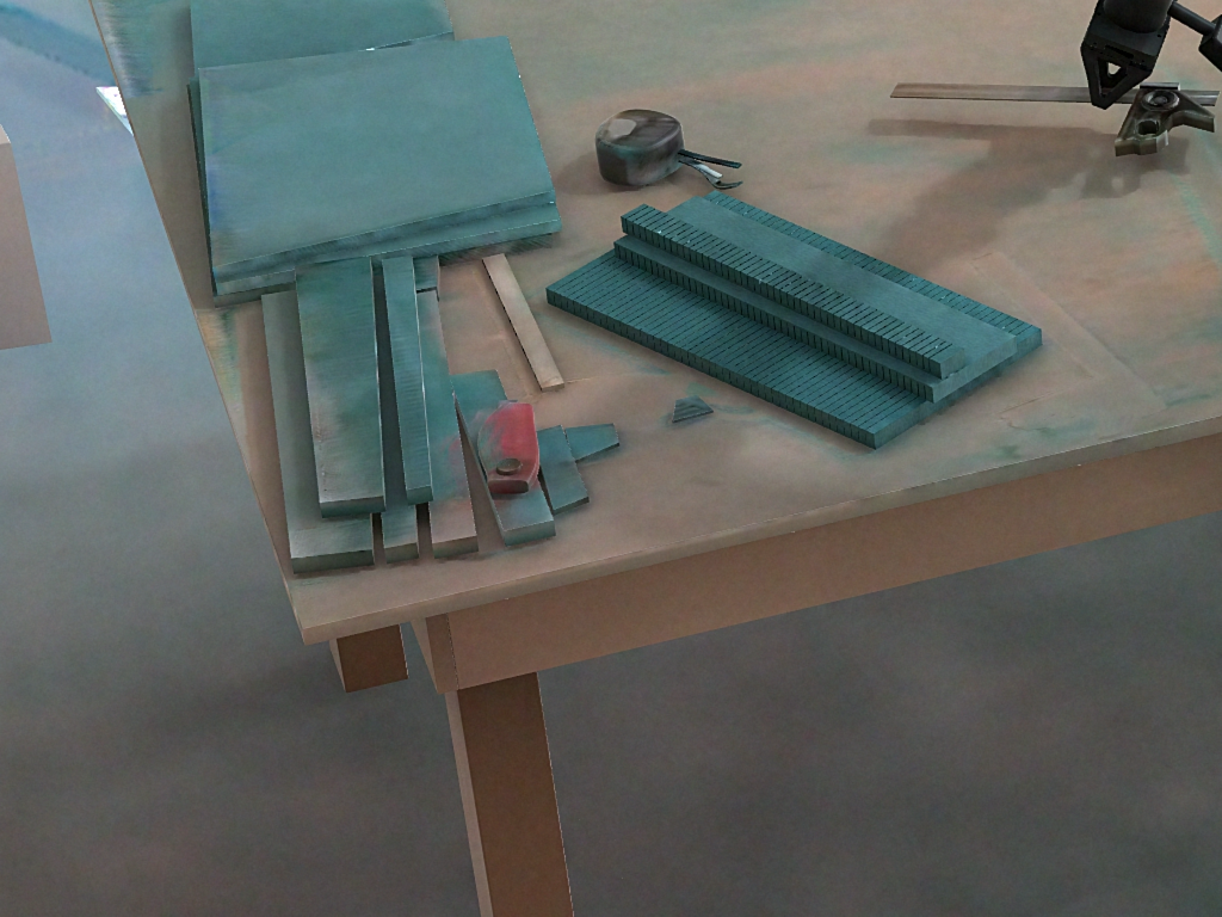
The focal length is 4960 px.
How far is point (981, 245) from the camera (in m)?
4.378
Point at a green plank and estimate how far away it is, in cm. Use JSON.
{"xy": [340, 457], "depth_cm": 414.4}
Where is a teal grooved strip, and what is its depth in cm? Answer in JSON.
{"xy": [915, 345], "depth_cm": 415.7}
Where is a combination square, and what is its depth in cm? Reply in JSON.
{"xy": [1159, 112], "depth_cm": 444.2}
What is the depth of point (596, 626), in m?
4.126
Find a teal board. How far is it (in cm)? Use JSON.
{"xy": [322, 184], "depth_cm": 453.2}
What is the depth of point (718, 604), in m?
4.145
